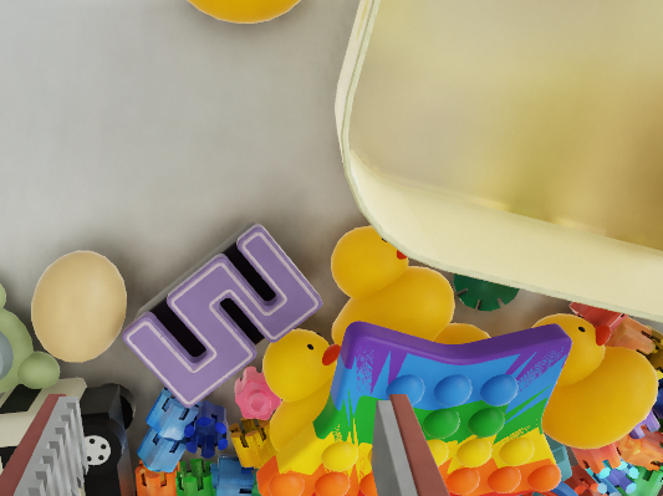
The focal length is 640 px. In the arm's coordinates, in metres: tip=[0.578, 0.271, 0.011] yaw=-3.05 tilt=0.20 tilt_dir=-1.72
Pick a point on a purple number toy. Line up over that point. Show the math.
Purple number toy: at (205, 308)
Spot straight below the gripper: (230, 295)
Offset right in the image ~ -0.008 m
Offset up in the image ~ -0.004 m
Image right, in the arm's axes = (cos(yaw), sin(yaw)) = (cos(-3.05), sin(-3.05)) = (-0.996, -0.091)
Image up, in the arm's axes = (-sin(yaw), cos(yaw)) = (0.091, -0.996)
Move = offset right * image right + offset up * image up = -0.008 * (-0.996, -0.091) + (-0.004) * (0.091, -0.996) = (0.008, 0.005) m
New position = tip + move = (0.578, 0.271) + (0.008, 0.005) = (0.586, 0.276) m
Length of the move = sqrt(0.008**2 + 0.005**2) = 0.009 m
Lined up already (within 0.02 m)? 0.009 < 0.02, so yes
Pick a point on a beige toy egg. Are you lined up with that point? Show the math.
Beige toy egg: at (77, 302)
Spot straight below the gripper: (230, 295)
Offset right in the image ~ -0.055 m
Offset up in the image ~ 0.000 m
Image right, in the arm's axes = (cos(yaw), sin(yaw)) = (cos(-3.05), sin(-3.05)) = (-0.996, -0.091)
Image up, in the arm's axes = (-sin(yaw), cos(yaw)) = (0.091, -0.996)
Move = offset right * image right + offset up * image up = -0.055 * (-0.996, -0.091) + 0.000 * (0.091, -0.996) = (0.055, 0.005) m
New position = tip + move = (0.578, 0.271) + (0.055, 0.005) = (0.633, 0.276) m
Length of the move = sqrt(0.055**2 + 0.005**2) = 0.055 m
Lined up (within 0.02 m)? 0.055 >= 0.02, so no
